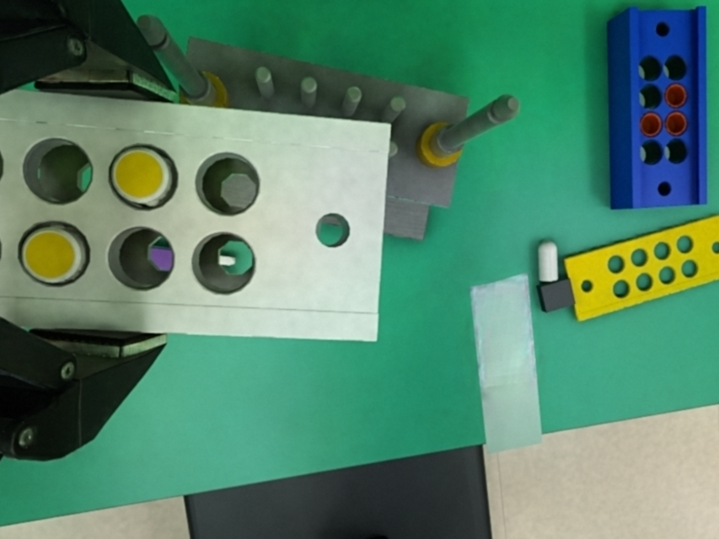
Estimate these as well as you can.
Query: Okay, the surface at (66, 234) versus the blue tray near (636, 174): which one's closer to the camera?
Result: That would be the surface at (66, 234).
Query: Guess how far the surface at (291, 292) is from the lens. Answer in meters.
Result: The depth is 0.151m.
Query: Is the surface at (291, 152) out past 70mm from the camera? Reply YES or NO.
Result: YES
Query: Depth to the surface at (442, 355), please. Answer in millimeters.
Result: Its depth is about 443mm.
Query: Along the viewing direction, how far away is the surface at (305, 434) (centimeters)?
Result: The camera is 43.7cm from the surface at (305, 434).
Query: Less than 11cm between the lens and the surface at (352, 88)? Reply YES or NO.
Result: NO
